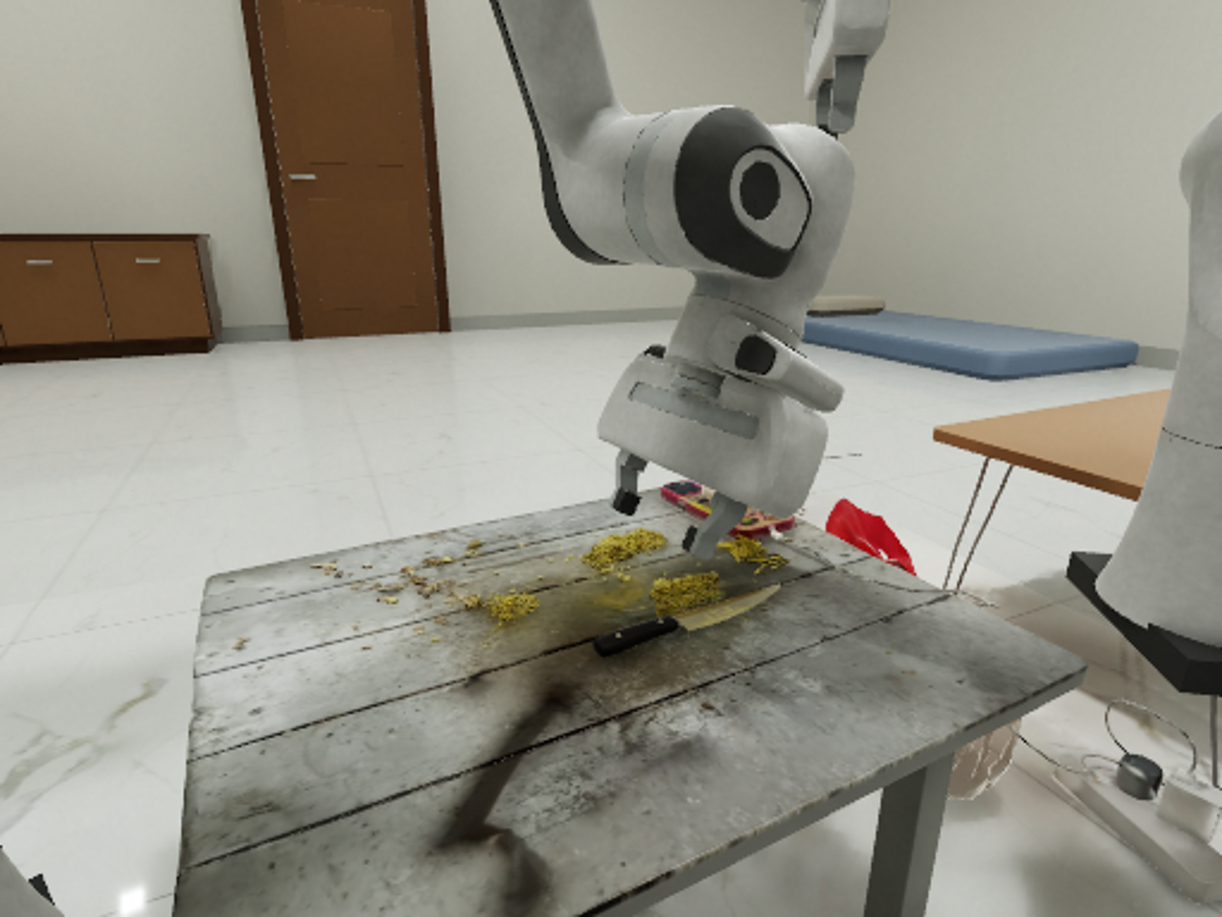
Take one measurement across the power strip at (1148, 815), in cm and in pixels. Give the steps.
True size ~ 9.4 cm
Opposite edges: (1126, 841), (1187, 773)
Apparent size = sqrt((1187 - 1126)**2 + (841 - 773)**2) = 91 px
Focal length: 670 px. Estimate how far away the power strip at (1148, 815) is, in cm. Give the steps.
Distance from the camera = focal length * true size / apparent size = 670 * 9.4 / 91 = 69.2 cm
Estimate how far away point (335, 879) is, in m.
0.327
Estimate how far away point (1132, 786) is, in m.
0.719
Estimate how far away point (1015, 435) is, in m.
0.933
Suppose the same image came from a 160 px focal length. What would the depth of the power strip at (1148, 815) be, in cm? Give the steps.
Distance from the camera = focal length * true size / apparent size = 160 * 9.4 / 91 = 16.5 cm
